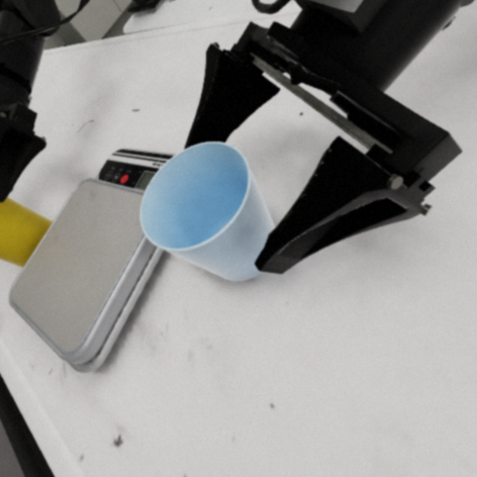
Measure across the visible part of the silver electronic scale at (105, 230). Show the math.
True size ≈ 20.3 cm
Opposite edges: (46, 344), (150, 150)
Size in the image = √((150 − 46)² + (344 − 150)²) = 220 px
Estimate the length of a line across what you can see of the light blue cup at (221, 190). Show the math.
True size ≈ 7.1 cm
Opposite edges: (189, 261), (240, 151)
Size in the image = √((240 − 189)² + (261 − 151)²) = 121 px
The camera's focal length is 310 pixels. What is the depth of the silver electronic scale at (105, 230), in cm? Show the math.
Depth = focal length × true size / size in the image = 310 × 20.3 / 220 = 28.6 cm
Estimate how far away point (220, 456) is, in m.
0.185
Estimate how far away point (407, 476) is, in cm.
14.4
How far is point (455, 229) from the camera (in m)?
0.180
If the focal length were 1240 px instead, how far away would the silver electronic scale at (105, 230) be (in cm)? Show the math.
Depth = focal length × true size / size in the image = 1240 × 20.3 / 220 = 114.4 cm
